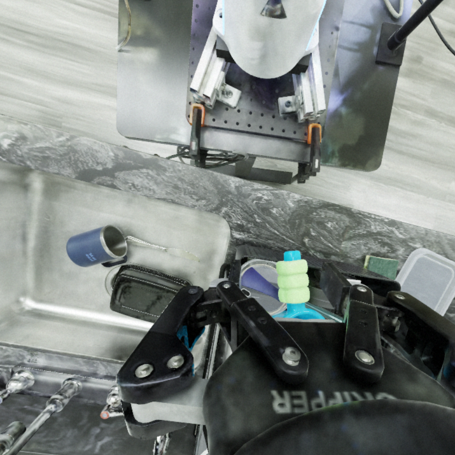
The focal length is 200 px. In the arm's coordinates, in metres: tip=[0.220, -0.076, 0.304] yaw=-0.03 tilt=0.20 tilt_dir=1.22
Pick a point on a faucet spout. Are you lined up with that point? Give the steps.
Faucet spout: pixel (15, 436)
Where the gripper would land: (250, 233)
Offset right in the image ≈ -0.310 m
Offset up in the image ≈ -0.240 m
Image right, in the arm's axes = (cos(yaw), sin(yaw)) = (cos(-0.03), sin(-0.03)) = (1.000, -0.030)
Image up, in the arm's axes = (-sin(yaw), cos(yaw)) = (0.030, 1.000)
Move = offset right * image right + offset up * image up = -0.310 * (1.000, -0.030) + (-0.240) * (0.030, 1.000) = (-0.317, -0.231) m
Goal = tip + move = (0.220, -0.076) + (-0.317, -0.231) = (-0.097, -0.307) m
Distance to move = sqrt((-0.317)^2 + (-0.231)^2) = 0.392 m
Lined up (within 0.02 m)? 0.392 >= 0.02, so no
